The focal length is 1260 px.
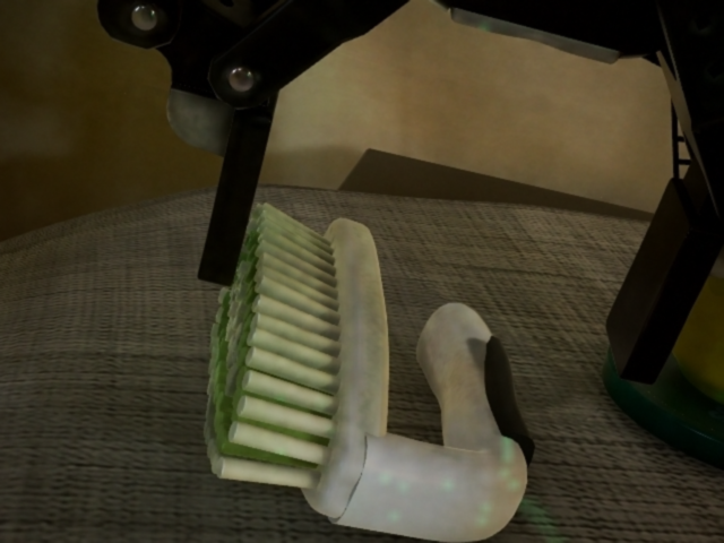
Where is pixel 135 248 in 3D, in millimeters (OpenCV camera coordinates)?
(-70, -7, 387)

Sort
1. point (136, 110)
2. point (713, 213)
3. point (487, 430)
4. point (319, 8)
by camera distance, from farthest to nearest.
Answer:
point (136, 110) → point (487, 430) → point (713, 213) → point (319, 8)

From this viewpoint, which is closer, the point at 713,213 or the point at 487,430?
the point at 713,213

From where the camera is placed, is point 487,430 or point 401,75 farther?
point 401,75

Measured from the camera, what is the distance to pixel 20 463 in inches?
9.82

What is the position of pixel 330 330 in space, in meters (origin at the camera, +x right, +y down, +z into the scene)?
(-0.006, 0.012, 0.257)

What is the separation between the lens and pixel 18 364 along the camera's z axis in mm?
293

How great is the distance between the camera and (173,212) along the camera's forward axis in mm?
425

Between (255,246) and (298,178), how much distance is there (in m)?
0.275

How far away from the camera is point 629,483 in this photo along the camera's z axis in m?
0.287

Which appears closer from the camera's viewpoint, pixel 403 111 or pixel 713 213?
pixel 713 213

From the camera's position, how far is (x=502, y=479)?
237 millimetres

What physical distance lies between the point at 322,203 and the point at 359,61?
0.116 meters

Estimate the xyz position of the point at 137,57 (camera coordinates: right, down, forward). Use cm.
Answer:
(-9.9, -9.5, 55.7)

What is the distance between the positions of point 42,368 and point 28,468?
4.7 centimetres

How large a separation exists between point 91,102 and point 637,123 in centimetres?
24.2

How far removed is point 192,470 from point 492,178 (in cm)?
29.2

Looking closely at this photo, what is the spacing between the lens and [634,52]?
0.215m

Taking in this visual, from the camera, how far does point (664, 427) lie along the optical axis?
1.012ft

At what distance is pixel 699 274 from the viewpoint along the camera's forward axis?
9.33 inches

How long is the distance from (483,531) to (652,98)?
1.052ft

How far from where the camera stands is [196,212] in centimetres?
42.2

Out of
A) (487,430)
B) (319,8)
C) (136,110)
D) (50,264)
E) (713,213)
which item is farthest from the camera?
(136,110)
